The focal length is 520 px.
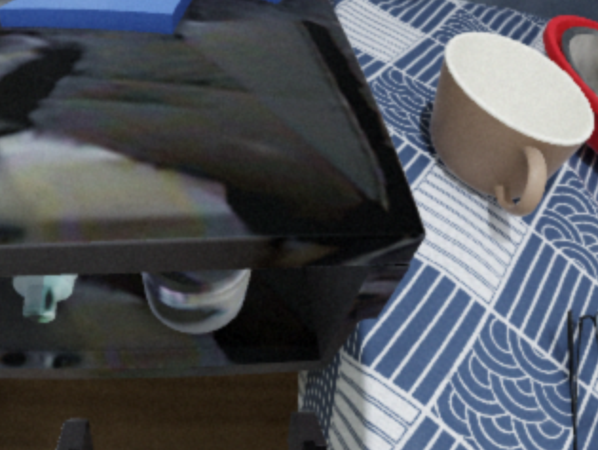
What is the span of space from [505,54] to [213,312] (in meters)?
0.261

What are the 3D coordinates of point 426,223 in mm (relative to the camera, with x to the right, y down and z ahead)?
(75, -2, 300)

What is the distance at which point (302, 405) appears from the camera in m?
0.356

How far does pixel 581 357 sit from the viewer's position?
0.868 feet

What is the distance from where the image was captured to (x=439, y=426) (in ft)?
0.731

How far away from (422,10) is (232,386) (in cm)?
77.0

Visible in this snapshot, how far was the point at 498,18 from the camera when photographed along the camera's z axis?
482 millimetres

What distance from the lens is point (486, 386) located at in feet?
0.794

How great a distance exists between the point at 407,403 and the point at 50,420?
865 millimetres

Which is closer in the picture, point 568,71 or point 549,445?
point 549,445

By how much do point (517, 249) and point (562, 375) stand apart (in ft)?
0.265

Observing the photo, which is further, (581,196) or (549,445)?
(581,196)

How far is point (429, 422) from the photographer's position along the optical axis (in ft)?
0.732

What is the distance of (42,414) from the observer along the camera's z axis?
2.822ft

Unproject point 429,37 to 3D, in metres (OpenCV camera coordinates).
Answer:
(0.121, -0.166, 0.439)

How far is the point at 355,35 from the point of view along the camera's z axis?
1.373ft

